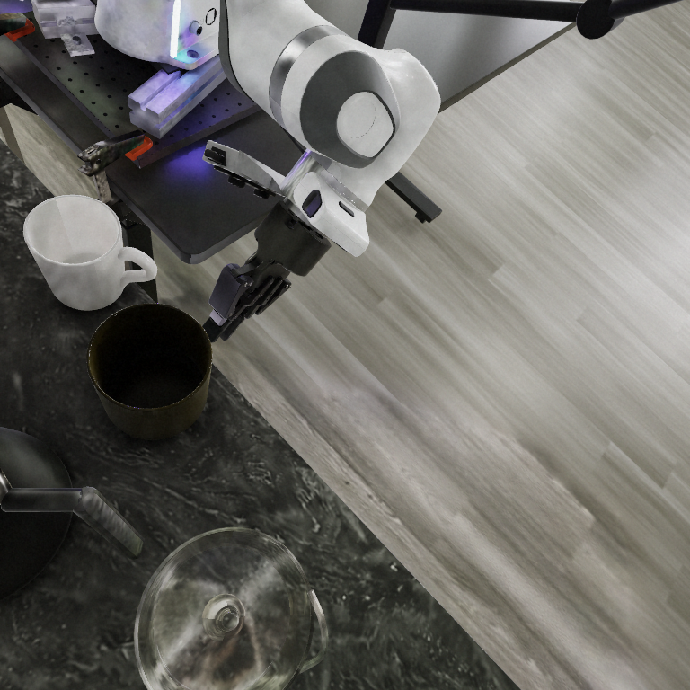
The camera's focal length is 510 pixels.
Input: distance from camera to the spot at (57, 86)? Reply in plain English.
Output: The z-distance from the camera to the spot at (57, 86) is 0.73m.
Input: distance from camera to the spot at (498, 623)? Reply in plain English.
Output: The z-distance from the camera to the spot at (498, 623) is 1.34m.
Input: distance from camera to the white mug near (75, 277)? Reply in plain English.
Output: The z-distance from the camera to the white mug near (75, 277) is 0.43m.
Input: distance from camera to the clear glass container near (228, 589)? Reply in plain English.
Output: The z-distance from the camera to the clear glass container near (228, 589) is 0.42m.
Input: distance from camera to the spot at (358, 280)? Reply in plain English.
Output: The z-distance from the camera to the spot at (358, 280) is 1.69m.
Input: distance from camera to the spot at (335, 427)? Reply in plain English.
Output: The z-distance from the camera to the spot at (335, 427) is 1.45m.
